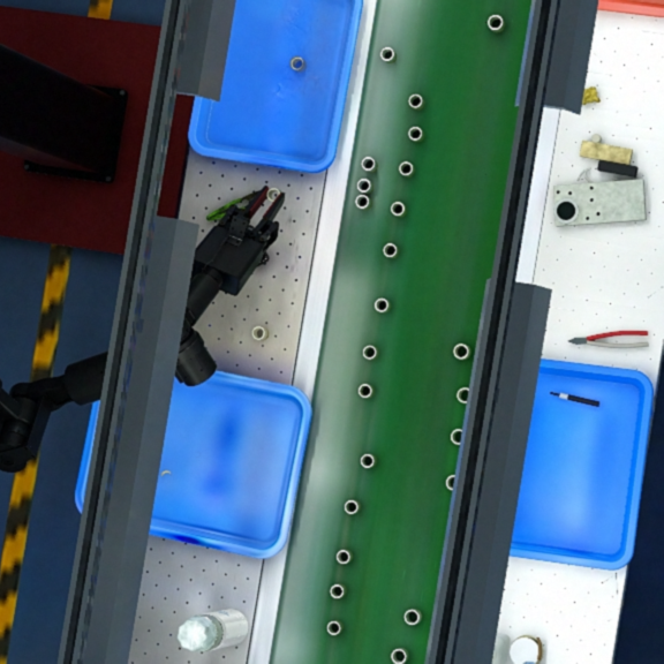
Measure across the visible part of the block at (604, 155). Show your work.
True size ≈ 10.3 cm
Opposite edges: (581, 145), (637, 169)
Size in the image = √((637 - 581)² + (169 - 145)²) = 61 px
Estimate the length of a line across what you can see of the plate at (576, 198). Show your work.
True size ≈ 14.8 cm
Opposite edges: (554, 198), (644, 192)
Size in the image = √((644 - 554)² + (198 - 192)²) = 90 px
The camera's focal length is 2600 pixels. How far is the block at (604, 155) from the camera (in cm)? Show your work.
Depth = focal length · true size / size in the image = 2600 · 10.3 / 61 = 439.0 cm
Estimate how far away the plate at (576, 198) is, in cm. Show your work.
Depth = focal length · true size / size in the image = 2600 · 14.8 / 90 = 427.6 cm
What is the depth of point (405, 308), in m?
4.42
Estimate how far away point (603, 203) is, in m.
4.33
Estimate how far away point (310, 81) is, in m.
4.47
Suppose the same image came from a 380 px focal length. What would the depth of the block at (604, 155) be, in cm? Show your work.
Depth = focal length · true size / size in the image = 380 · 10.3 / 61 = 64.2 cm
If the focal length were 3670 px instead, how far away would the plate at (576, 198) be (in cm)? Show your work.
Depth = focal length · true size / size in the image = 3670 · 14.8 / 90 = 603.5 cm
